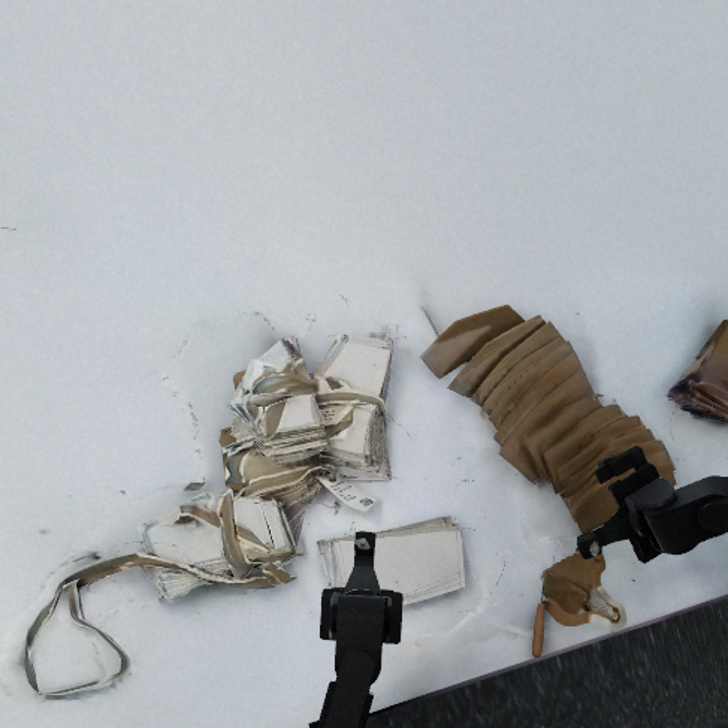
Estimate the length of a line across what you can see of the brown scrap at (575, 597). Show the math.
True size ≈ 8.0 cm
Edges: (546, 609), (602, 587)
Apparent size = √((602 - 546)² + (609 - 587)²) = 60 px
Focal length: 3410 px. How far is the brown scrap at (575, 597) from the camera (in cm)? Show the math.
Depth = focal length · true size / apparent size = 3410 · 8.0 / 60 = 454.7 cm
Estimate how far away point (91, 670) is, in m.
4.51
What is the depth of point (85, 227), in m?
4.70
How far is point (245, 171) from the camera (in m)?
4.71
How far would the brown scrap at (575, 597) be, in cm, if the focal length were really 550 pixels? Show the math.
Depth = focal length · true size / apparent size = 550 · 8.0 / 60 = 73.3 cm
